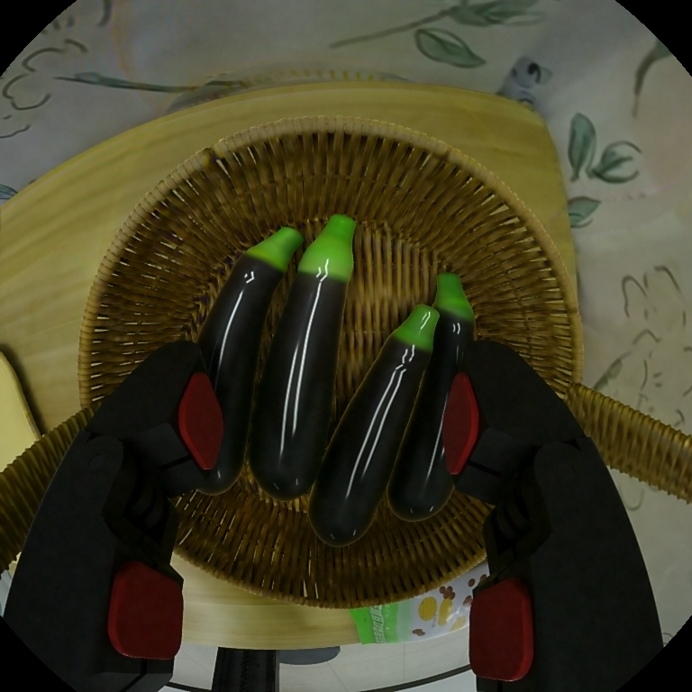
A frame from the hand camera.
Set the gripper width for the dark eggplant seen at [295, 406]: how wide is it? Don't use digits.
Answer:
Thirty-six millimetres
